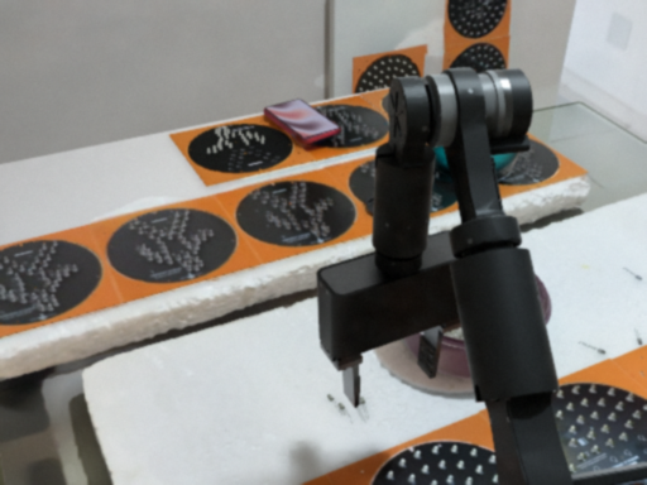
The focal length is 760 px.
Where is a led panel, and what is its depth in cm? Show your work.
Position in the image: (177, 250)
Endpoints: (106, 263), (237, 227)
Size in pixels = sqrt((237 - 106)**2 + (263 - 227)**2) = 136 px
Actual size ~ 20.0 cm
Distance = focal length * actual size / size in pixels = 760 * 20.0 / 136 = 111.8 cm
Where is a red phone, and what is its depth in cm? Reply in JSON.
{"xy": [295, 120], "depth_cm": 141.5}
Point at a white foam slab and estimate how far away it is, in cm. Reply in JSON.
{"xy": [82, 186], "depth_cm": 125.9}
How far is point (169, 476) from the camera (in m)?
0.811
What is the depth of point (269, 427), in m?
0.867
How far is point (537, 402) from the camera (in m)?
0.529
